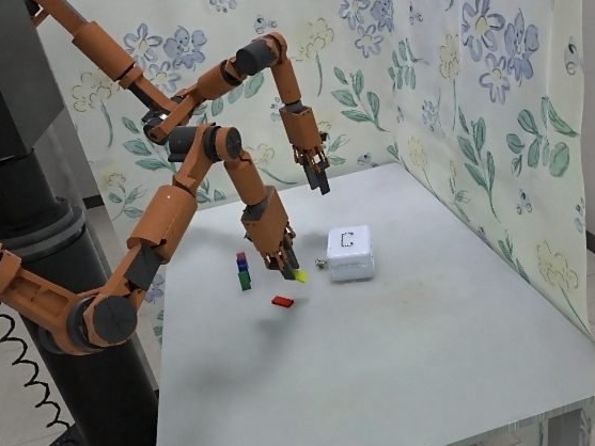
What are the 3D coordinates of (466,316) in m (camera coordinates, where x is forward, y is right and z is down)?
(0.942, 0.297, 0.164)

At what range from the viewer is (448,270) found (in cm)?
107.4

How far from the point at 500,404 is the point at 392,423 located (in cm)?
15.6

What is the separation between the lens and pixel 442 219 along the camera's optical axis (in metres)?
1.26

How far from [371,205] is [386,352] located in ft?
1.82

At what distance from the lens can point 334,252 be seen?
3.605 feet

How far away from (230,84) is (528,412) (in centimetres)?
81.4

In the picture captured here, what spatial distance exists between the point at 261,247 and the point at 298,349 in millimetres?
192

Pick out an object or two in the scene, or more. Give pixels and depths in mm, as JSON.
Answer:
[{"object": "white lock box", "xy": [342, 244], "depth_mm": 1114}]

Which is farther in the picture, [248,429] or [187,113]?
[187,113]

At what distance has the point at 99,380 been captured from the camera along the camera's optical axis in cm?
103.8

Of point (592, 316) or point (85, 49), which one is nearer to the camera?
point (85, 49)

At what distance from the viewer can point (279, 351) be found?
960 mm

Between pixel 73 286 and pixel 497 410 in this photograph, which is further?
pixel 73 286

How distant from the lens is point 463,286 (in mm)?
1019

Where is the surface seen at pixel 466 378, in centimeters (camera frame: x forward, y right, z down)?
(81.9, 25.8, 23.7)

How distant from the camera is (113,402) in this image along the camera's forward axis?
3.504 feet

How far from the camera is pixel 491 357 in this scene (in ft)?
2.77
